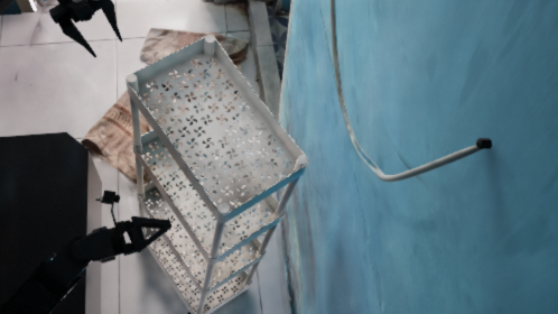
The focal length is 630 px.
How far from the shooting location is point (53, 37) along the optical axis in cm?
222.6

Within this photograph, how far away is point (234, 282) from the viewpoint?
71.82 inches

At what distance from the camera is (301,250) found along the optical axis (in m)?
1.573

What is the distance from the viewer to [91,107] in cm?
210.0

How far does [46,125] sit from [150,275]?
2.072 feet

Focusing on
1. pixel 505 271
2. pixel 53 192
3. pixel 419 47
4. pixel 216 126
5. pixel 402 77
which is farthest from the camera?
pixel 53 192

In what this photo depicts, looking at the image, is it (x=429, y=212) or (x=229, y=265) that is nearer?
(x=429, y=212)

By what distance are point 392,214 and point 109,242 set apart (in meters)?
0.689

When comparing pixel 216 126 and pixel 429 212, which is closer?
pixel 429 212

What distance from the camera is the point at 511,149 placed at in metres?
0.445

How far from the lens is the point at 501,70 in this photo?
450 millimetres

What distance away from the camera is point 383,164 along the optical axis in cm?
77.5

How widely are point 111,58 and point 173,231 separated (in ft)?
2.840

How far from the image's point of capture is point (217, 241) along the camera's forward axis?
3.857 ft

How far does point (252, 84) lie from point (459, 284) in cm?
168.5

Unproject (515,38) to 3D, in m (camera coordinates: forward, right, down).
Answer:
(0.426, 0.161, -0.080)

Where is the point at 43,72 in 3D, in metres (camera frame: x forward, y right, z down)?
(2.153, -0.808, -0.290)

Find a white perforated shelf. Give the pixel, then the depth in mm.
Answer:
(278, 134), 1157 mm
